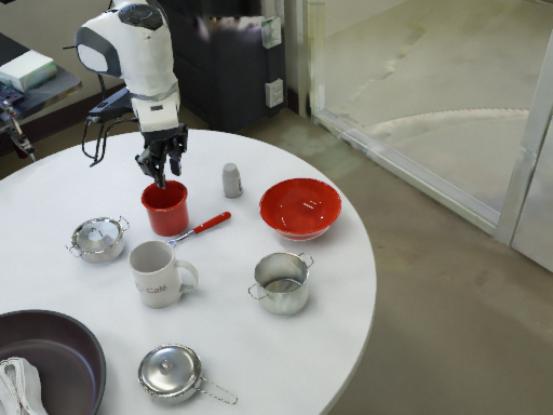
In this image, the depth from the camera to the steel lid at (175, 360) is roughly 0.97 metres.
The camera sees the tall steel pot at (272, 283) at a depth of 1.12 metres.
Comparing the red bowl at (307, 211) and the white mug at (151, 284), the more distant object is the red bowl.
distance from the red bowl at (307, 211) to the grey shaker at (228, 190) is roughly 0.17 metres
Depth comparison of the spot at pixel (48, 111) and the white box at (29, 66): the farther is the spot at pixel (48, 111).
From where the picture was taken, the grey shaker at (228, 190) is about 1.29 metres away.
